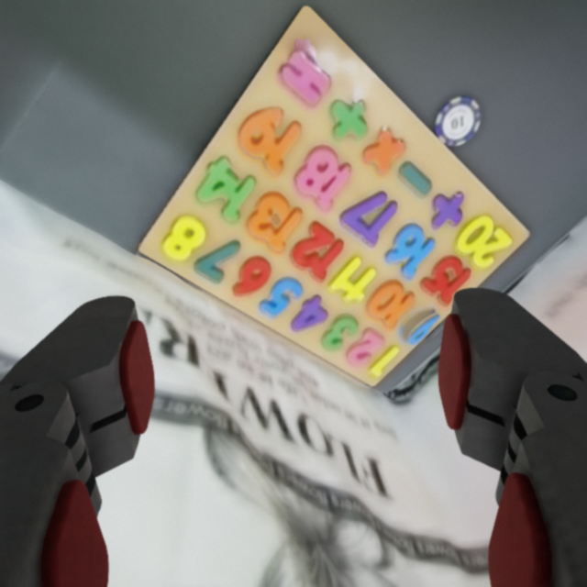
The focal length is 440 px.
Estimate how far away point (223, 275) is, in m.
0.393
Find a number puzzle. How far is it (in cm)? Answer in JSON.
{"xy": [329, 192], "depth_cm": 37.0}
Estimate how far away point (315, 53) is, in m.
0.317
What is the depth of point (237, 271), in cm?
39.7
